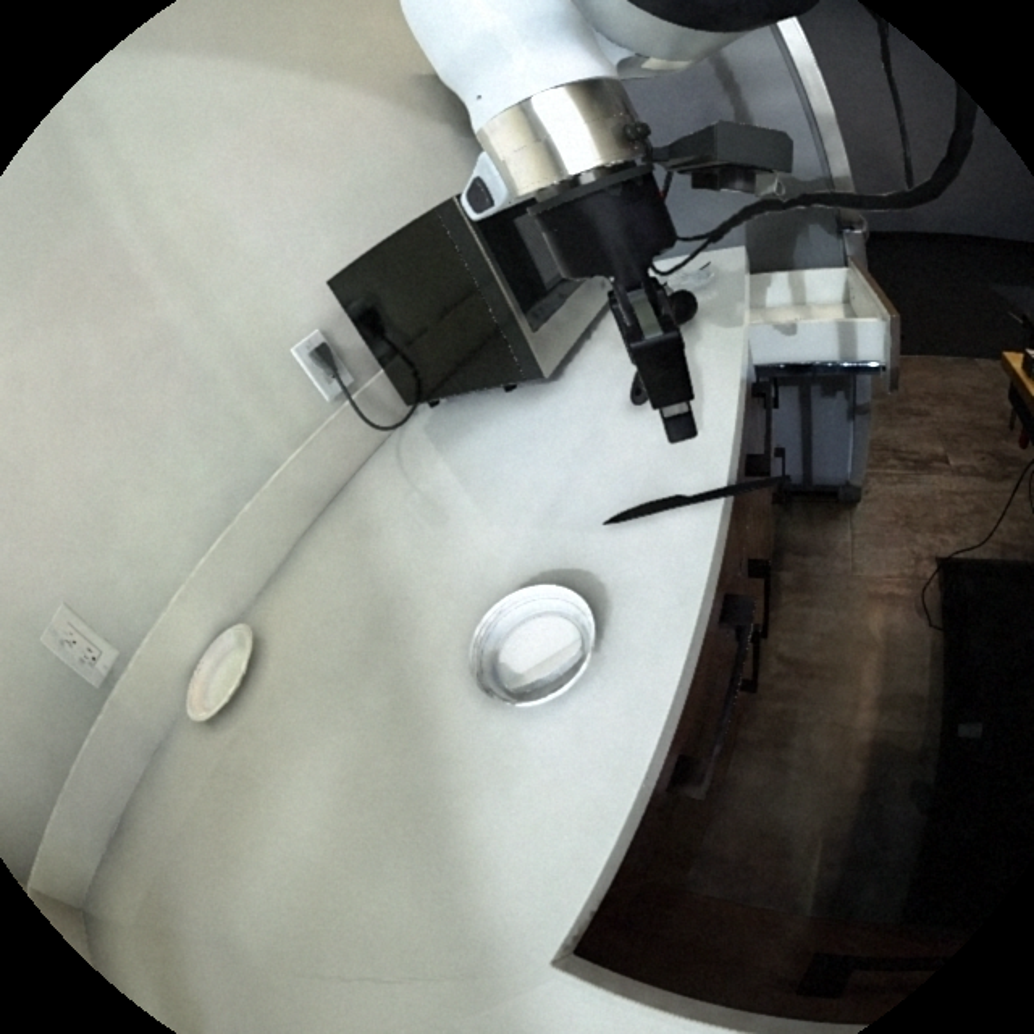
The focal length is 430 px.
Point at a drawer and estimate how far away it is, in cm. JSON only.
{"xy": [857, 336], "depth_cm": 51.5}
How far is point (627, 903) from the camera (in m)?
0.258
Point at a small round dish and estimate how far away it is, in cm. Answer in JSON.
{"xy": [503, 661], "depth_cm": 29.8}
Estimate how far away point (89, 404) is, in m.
0.353
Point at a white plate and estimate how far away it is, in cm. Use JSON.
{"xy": [212, 695], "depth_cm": 43.1}
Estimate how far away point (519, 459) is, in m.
0.490
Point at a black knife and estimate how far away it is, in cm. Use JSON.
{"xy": [632, 512], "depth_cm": 34.5}
